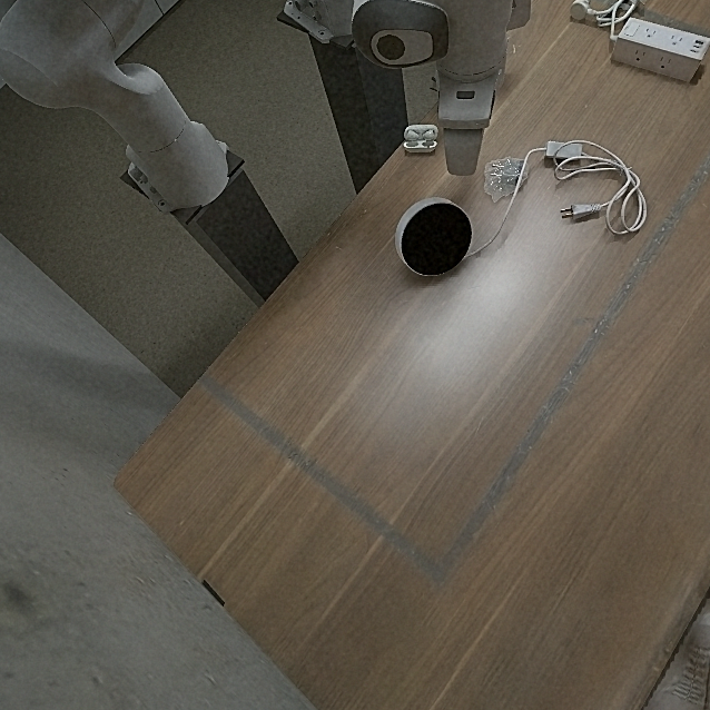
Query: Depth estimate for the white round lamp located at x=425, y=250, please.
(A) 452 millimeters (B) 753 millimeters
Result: B
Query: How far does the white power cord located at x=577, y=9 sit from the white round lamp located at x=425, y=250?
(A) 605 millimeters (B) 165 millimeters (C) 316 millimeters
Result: A
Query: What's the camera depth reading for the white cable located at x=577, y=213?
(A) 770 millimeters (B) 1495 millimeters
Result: A
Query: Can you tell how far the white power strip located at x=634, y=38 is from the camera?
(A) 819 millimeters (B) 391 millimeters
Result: A
